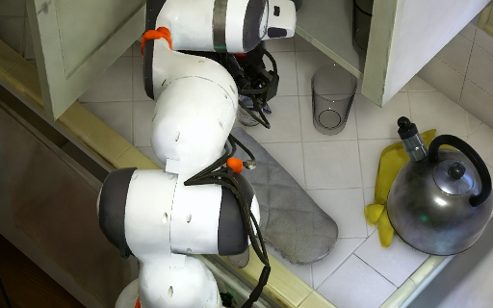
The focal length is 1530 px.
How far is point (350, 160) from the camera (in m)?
2.958
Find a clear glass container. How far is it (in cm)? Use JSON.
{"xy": [329, 106], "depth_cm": 288.3}
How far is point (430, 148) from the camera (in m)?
2.770
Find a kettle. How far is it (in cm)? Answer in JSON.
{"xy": [455, 229], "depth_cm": 277.1}
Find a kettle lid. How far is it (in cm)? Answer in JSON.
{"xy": [460, 182], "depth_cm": 276.7}
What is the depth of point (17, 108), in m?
3.625
